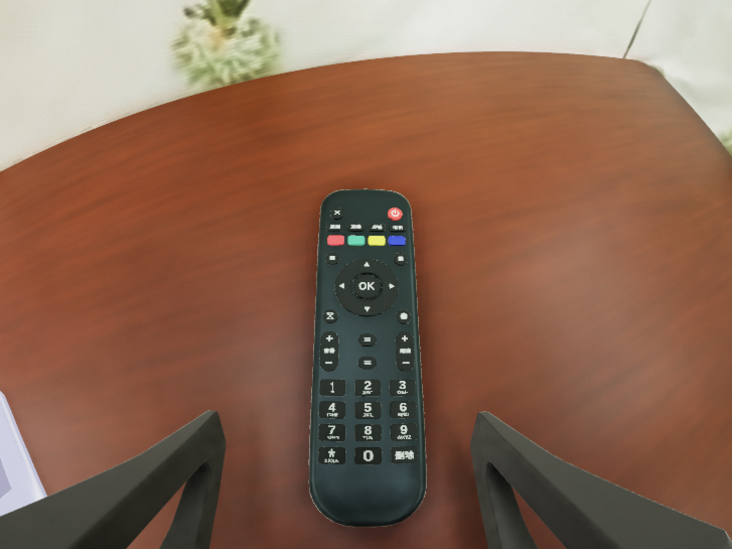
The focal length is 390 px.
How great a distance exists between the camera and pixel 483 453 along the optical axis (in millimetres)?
95

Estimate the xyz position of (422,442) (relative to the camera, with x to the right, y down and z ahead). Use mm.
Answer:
(20, 61, 132)

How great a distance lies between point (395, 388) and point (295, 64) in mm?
246

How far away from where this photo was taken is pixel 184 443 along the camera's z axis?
3.03 inches

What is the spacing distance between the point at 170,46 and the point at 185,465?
0.803 ft

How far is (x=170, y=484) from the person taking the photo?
2.68 inches

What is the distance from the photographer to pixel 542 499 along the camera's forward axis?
62 mm

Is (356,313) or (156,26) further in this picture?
(156,26)

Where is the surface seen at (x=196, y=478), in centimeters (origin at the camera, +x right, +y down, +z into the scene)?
(-4.5, 5.4, 8.8)

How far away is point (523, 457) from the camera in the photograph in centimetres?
7.2

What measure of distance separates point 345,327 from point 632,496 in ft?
0.382

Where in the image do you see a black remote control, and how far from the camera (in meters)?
[353,244], 0.168 meters

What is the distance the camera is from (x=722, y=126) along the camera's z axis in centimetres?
27.7

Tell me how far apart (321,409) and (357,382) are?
17mm

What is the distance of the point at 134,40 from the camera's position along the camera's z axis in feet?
0.600

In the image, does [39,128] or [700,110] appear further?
[700,110]

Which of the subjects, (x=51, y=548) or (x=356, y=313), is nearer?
(x=51, y=548)

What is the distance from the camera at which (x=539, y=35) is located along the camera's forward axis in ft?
0.909
